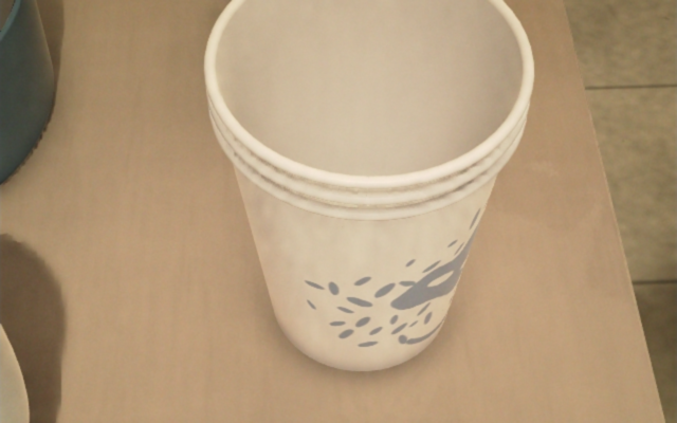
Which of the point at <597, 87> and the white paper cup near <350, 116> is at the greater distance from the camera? The point at <597, 87>
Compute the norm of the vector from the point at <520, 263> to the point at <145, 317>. 11.2 cm
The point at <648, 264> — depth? 143.1 cm
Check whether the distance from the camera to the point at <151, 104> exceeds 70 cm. Nope
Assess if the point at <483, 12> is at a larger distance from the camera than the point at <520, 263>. Nope
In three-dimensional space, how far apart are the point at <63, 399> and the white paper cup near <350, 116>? 11.1 cm
